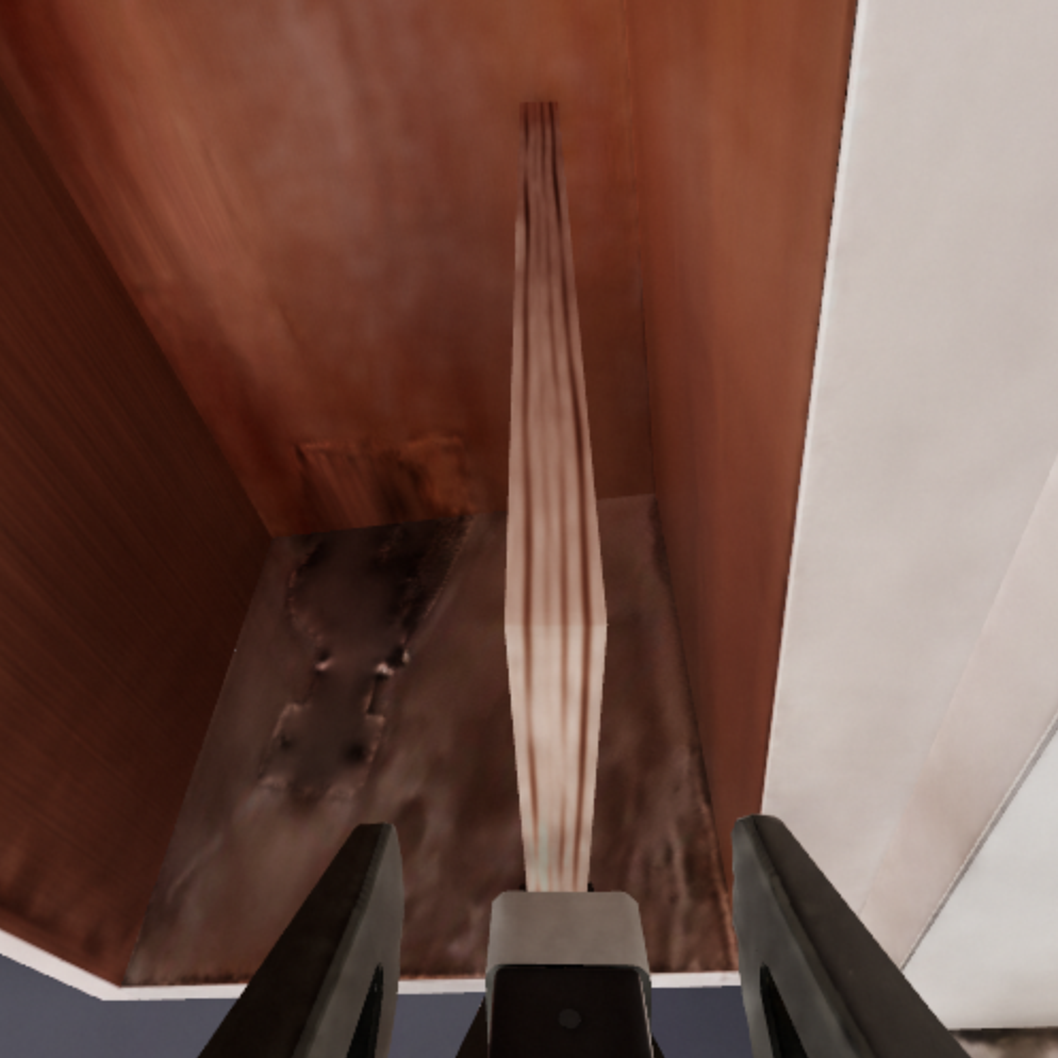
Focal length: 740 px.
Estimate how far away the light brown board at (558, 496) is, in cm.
13.9
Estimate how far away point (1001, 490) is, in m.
0.117
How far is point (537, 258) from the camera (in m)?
0.211
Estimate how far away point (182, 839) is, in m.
0.394
